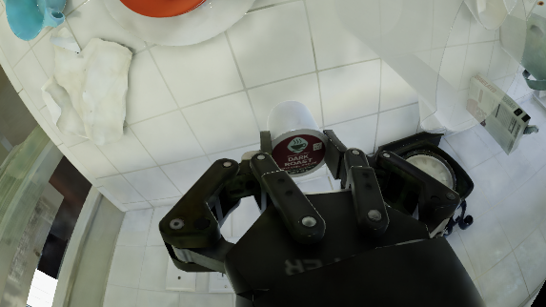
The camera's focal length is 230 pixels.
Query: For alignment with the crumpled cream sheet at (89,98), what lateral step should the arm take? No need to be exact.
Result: Approximately 0.29 m to the left.
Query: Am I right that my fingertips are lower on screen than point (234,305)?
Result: No.
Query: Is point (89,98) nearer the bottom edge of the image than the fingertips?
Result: No.
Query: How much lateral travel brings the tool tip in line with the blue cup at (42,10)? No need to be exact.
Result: Estimate: 0.36 m to the left.
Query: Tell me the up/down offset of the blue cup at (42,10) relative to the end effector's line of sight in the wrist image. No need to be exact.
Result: You need 0.16 m up.
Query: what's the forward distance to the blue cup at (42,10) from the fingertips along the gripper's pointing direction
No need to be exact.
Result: 0.11 m.
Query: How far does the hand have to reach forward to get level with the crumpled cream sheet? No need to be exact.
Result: Still 0.14 m.
